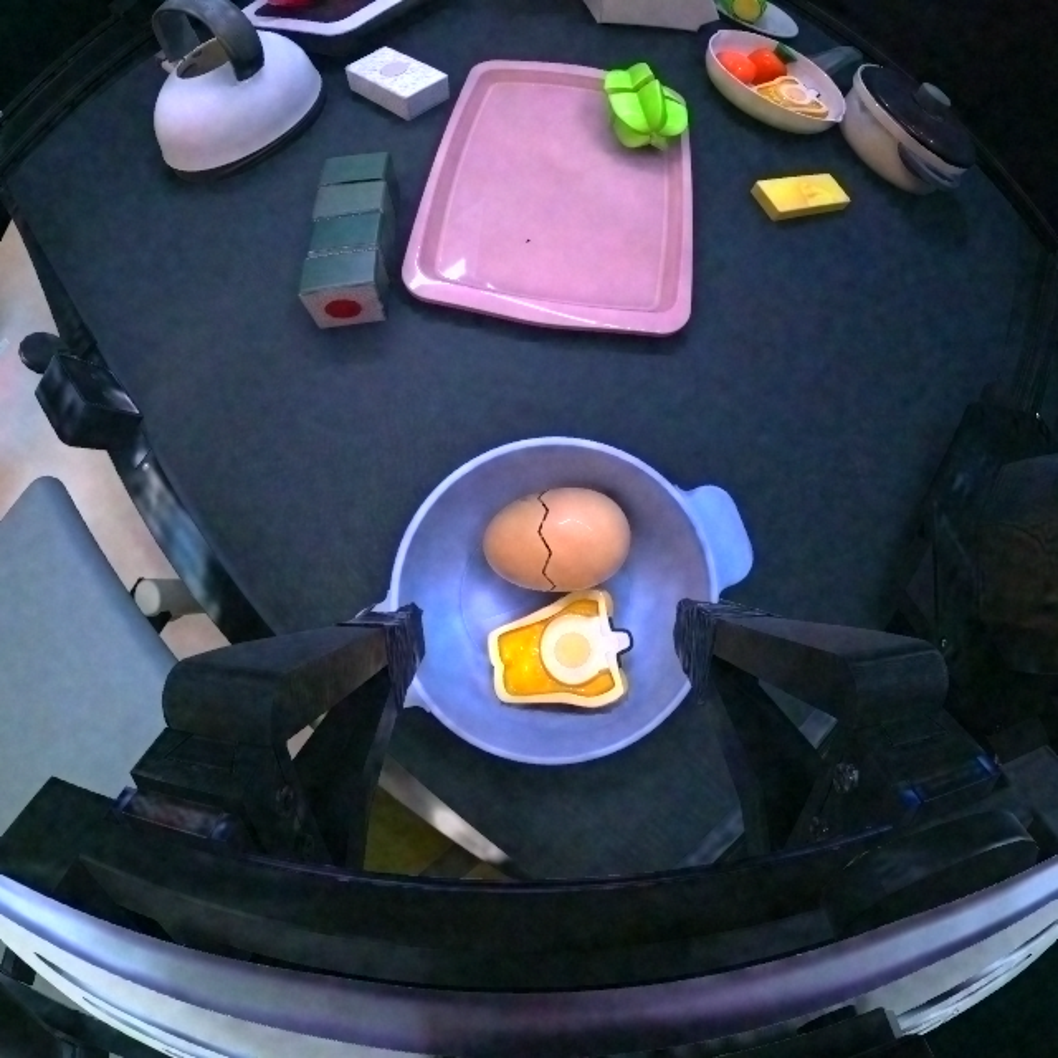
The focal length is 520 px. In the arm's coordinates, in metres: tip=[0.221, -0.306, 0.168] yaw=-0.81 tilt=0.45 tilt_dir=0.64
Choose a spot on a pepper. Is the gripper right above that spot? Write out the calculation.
Pepper: at (567, 647)
Spot straight below the gripper: (530, 601)
Gap right in the image ≈ 0.015 m
Gap up in the image ≈ -0.018 m
Image right, in the arm's axes = (cos(yaw), sin(yaw)) = (cos(-0.81), sin(-0.81)) = (0.689, -0.724)
Image up, in the arm's axes = (-sin(yaw), cos(yaw)) = (0.724, 0.689)
Move = gap right × image right + gap up × image up = 0.015 × (0.689, -0.724) + (-0.018) × (0.724, 0.689) = (-0.003, -0.023) m
Goal = tip + move = (0.221, -0.306) + (-0.003, -0.023) = (0.218, -0.329) m
Distance to move = √((-0.003)² + (-0.023)²) = 0.023 m
Lined up (within 0.02 m)? 0.023 ≥ 0.02, so no
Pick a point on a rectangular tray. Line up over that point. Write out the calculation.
Rectangular tray: at (589, 255)
Spot straight below the gripper: (530, 601)
Gap right in the image ≈ 0.032 m
Gap up in the image ≈ 0.180 m
Image right, in the arm's axes = (cos(yaw), sin(yaw)) = (cos(-0.81), sin(-0.81)) = (0.689, -0.724)
Image up, in the arm's axes = (-sin(yaw), cos(yaw)) = (0.724, 0.689)
Move = gap right × image right + gap up × image up = 0.032 × (0.689, -0.724) + 0.180 × (0.724, 0.689) = (0.152, 0.101) m
Goal = tip + move = (0.221, -0.306) + (0.152, 0.101) = (0.373, -0.205) m
Distance to move = √(0.152² + 0.101²) = 0.182 m
Lined up before moving (within 0.02 m)? 0.182 ≥ 0.02, so no
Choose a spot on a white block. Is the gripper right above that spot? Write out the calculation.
White block: at (395, 73)
Spot straight below the gripper: (530, 601)
Gap right in the image ≈ -0.089 m
Gap up in the image ≈ 0.330 m
Image right, in the arm's axes = (cos(yaw), sin(yaw)) = (cos(-0.81), sin(-0.81)) = (0.689, -0.724)
Image up, in the arm's axes = (-sin(yaw), cos(yaw)) = (0.724, 0.689)
Move = gap right × image right + gap up × image up = -0.089 × (0.689, -0.724) + 0.330 × (0.724, 0.689) = (0.178, 0.292) m
Goal = tip + move = (0.221, -0.306) + (0.178, 0.292) = (0.399, -0.014) m
Distance to move = √(0.178² + 0.292²) = 0.342 m
Lined up (within 0.02 m)? 0.342 ≥ 0.02, so no
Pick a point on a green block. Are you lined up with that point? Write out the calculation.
Green block: at (331, 235)
Spot straight below the gripper: (530, 601)
Gap right in the image ≈ -0.098 m
Gap up in the image ≈ 0.170 m
Image right, in the arm's axes = (cos(yaw), sin(yaw)) = (cos(-0.81), sin(-0.81)) = (0.689, -0.724)
Image up, in the arm's axes = (-sin(yaw), cos(yaw)) = (0.724, 0.689)
Move = gap right × image right + gap up × image up = -0.098 × (0.689, -0.724) + 0.170 × (0.724, 0.689) = (0.056, 0.188) m
Goal = tip + move = (0.221, -0.306) + (0.056, 0.188) = (0.277, -0.118) m
Distance to move = √(0.056² + 0.188²) = 0.196 m
Lined up (within 0.02 m)? 0.196 ≥ 0.02, so no
